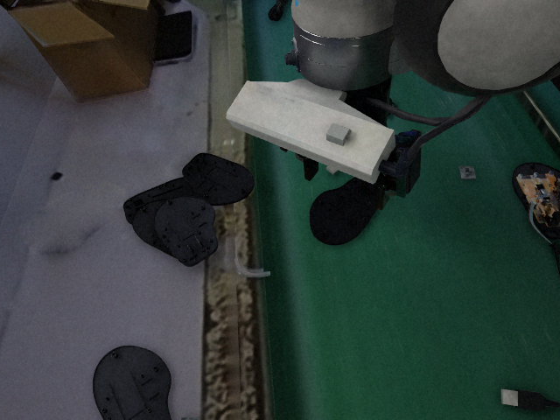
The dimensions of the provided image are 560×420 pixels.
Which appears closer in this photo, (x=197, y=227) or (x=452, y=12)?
(x=452, y=12)

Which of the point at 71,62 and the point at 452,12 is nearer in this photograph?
the point at 452,12

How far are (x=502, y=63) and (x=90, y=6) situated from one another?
70.3 centimetres

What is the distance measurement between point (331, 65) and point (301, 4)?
4.8cm

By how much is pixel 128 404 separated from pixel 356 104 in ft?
1.138

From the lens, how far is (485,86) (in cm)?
23.0

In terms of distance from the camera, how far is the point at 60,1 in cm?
68.8

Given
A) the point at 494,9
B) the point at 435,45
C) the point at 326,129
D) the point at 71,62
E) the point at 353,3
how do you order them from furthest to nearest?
the point at 71,62, the point at 326,129, the point at 353,3, the point at 435,45, the point at 494,9

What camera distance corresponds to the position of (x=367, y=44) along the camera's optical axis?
1.051ft

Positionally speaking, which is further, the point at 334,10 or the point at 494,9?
the point at 334,10

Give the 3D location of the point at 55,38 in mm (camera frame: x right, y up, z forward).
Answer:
(-313, 240, 616)

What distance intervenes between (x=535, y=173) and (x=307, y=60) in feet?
1.143

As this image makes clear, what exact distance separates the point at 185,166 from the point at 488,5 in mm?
463

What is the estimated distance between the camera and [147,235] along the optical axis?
541mm

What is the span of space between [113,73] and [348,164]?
1.787ft

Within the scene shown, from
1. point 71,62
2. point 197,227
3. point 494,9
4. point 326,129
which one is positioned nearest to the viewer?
point 494,9

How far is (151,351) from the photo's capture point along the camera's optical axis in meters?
0.450

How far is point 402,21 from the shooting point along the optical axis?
0.759ft

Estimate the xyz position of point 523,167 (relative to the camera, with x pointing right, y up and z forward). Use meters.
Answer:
(0.302, 0.053, 0.556)

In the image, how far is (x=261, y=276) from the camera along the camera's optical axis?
0.478 m

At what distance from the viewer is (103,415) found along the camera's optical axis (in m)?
0.417

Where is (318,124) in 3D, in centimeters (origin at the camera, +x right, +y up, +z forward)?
(2.9, 6.4, 33.2)

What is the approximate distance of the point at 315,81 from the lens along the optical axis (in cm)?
35.8
